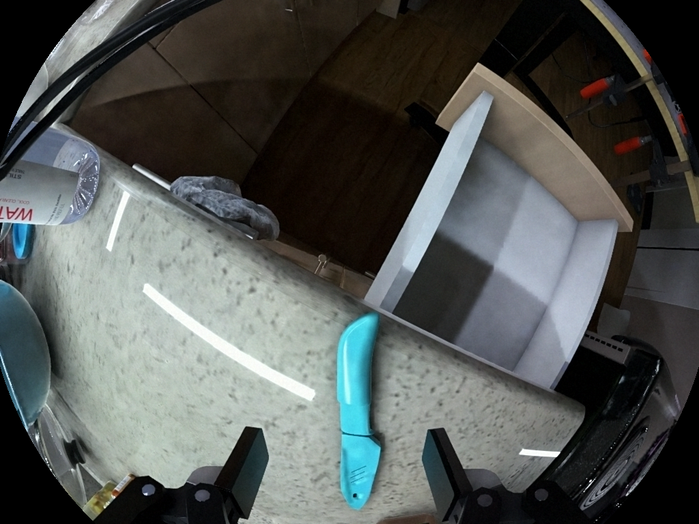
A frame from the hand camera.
1. How much larger is the depth of pixel [433, 337] than that of the turquoise knife at [360, 384] in cm?
Estimated 2.6 cm.
2. Would you say pixel [200, 94] lies more than 80 cm from where the camera is?
No
3. Please report the distance between the lens and the grey towel at [224, 204]. I need it in cm.
The grey towel at [224, 204] sits about 21.3 cm away.
4. How far away does pixel [392, 253] sit from the point where this was shot in cm?
The camera is 26.1 cm from pixel [392, 253].
5. Report the point-to-point distance between the grey towel at [224, 204] and pixel [158, 355]. I need it in cm.
Roughly 14.7 cm in a straight line.
6. Okay, pixel [295, 62] versus pixel [353, 316]: which one's closer to the camera?
Going with pixel [353, 316].
